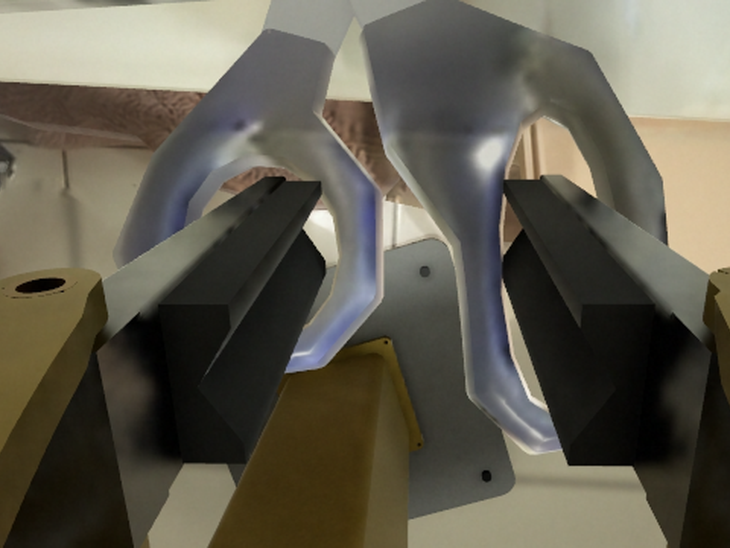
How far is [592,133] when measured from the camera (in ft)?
0.43

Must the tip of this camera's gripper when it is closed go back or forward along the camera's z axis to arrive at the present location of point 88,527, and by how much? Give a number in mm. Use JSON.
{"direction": "back", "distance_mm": 72}

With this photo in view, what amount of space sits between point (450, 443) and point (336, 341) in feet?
3.07

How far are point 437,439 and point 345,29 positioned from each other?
3.084ft

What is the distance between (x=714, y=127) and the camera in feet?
0.75

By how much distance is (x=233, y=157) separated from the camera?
0.14m

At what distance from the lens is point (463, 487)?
1.03 meters

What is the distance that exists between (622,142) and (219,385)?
96mm

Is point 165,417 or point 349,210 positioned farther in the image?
point 349,210

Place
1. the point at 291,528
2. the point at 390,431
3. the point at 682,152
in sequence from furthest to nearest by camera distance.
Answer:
the point at 390,431
the point at 291,528
the point at 682,152

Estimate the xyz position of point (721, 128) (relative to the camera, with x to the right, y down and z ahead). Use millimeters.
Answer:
(133, -54, 229)

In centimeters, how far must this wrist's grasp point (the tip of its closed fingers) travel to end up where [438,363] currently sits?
87.4

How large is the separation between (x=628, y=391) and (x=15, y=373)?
0.06m

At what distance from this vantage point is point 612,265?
0.249 feet

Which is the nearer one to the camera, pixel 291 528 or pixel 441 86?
pixel 441 86

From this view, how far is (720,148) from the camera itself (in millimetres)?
230

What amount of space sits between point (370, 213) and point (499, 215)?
27 millimetres

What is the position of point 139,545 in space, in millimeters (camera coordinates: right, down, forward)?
(-22, 27, 64)

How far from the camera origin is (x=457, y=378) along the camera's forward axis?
0.99 meters

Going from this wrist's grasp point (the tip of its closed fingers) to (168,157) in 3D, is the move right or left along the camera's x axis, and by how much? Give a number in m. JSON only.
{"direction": "left", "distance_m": 0.051}

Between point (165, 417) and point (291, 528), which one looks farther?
point (291, 528)

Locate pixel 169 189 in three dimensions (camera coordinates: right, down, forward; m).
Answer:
(-0.040, -0.017, 0.134)

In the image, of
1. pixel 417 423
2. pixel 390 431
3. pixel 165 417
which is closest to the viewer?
pixel 165 417

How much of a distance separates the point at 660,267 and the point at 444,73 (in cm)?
7.5

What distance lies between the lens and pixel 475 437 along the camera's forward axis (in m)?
1.01

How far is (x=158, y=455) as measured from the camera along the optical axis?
6.9 centimetres

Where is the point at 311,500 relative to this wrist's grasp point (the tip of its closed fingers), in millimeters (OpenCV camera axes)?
(-62, 228, 486)
